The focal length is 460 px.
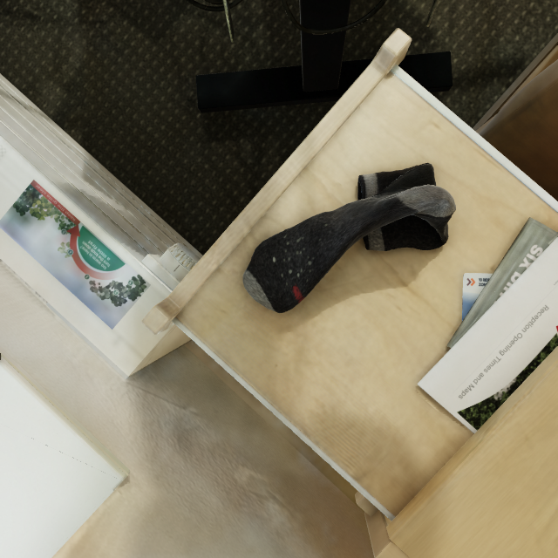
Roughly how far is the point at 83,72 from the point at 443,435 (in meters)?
1.244

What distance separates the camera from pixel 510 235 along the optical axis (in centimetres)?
45.9

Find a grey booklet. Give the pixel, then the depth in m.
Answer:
(531, 231), 0.451 m

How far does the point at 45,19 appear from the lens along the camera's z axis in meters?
1.225

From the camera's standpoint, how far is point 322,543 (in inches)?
24.05

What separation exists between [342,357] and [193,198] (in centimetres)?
83.9

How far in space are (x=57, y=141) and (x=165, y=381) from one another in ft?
1.685

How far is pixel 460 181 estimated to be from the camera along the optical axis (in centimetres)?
46.1

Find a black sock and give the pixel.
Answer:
[403,205]

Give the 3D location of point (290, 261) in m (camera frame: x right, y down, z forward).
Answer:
(0.011, -0.017, 0.431)

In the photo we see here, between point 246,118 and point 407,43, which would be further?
point 246,118

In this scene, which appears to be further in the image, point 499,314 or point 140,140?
point 140,140

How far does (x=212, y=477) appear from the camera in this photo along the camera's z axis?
0.541 m

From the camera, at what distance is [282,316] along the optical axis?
475 millimetres

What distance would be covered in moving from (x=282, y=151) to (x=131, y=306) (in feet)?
2.421

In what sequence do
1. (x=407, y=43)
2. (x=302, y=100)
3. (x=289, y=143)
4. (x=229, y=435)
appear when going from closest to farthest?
(x=407, y=43)
(x=229, y=435)
(x=302, y=100)
(x=289, y=143)

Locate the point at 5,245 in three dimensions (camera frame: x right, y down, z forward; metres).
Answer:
(-0.350, -0.043, 0.586)

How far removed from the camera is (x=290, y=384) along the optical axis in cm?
47.5

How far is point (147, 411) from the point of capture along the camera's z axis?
556 mm
